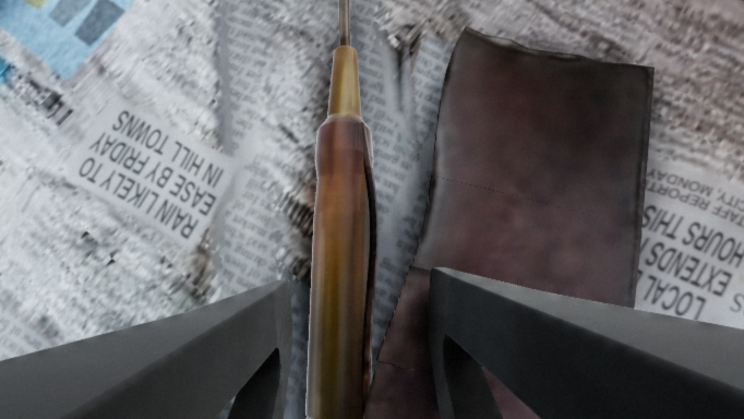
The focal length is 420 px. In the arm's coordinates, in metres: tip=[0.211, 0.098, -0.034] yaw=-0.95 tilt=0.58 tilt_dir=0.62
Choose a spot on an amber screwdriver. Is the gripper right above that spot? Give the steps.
Amber screwdriver: pixel (336, 148)
Where the gripper would land: (358, 305)
Gap right in the picture ≈ -0.005 m
Gap up in the picture ≈ 0.033 m
Picture right, in the arm's axes = (cos(yaw), sin(yaw)) = (cos(-0.95), sin(-0.95)) = (0.582, -0.813)
Picture up, in the arm's axes = (-sin(yaw), cos(yaw)) = (0.813, 0.582)
Move = gap right × picture right + gap up × picture up = -0.005 × (0.582, -0.813) + 0.033 × (0.813, 0.582) = (0.024, 0.023) m
Target = tip + move = (0.211, 0.098) + (0.024, 0.023) = (0.235, 0.121) m
Length of the move = √(0.024² + 0.023²) = 0.033 m
Lined up (within 0.02 m)? 0.033 ≥ 0.02, so no
